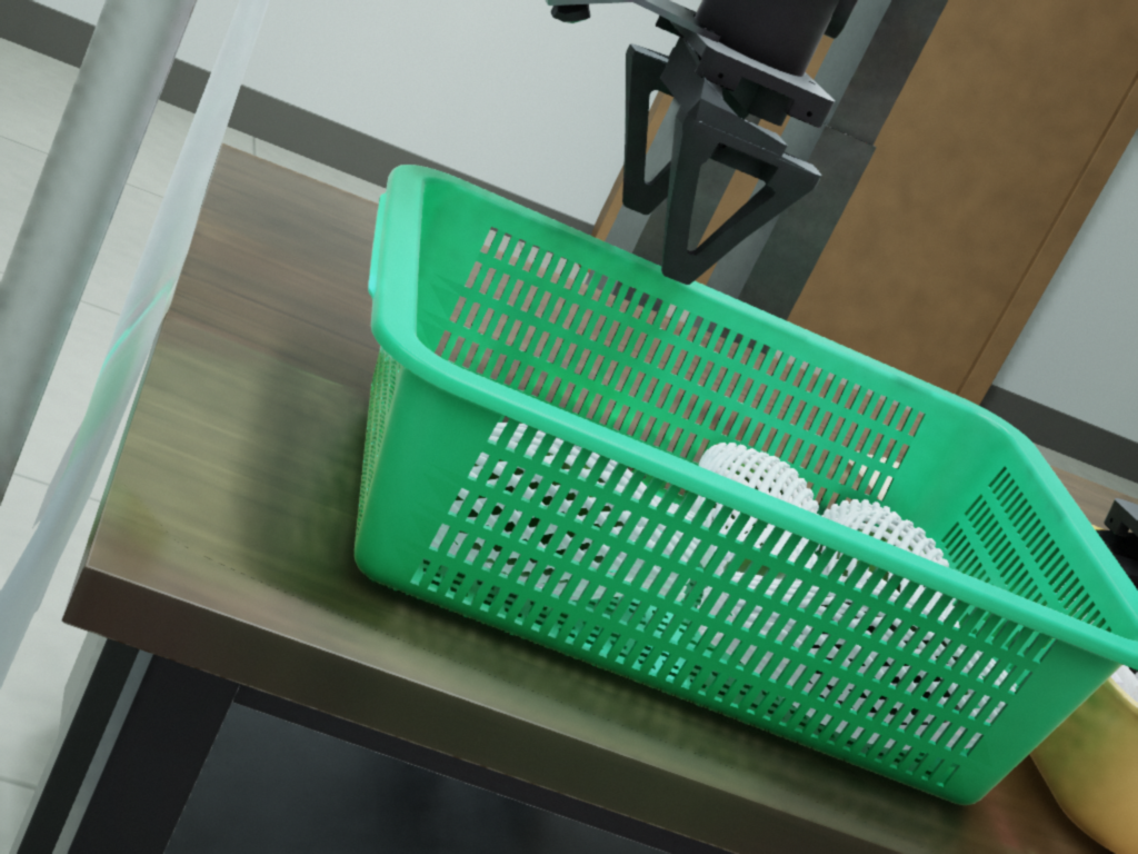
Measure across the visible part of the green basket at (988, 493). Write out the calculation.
Real span ≈ 31.3 cm
Edge pixels: (376, 363), (1108, 677)
Apparent span = √((1108 − 376)² + (677 − 363)²) = 797 px
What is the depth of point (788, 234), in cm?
152.3
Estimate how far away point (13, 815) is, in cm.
177.3
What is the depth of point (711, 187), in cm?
149.7
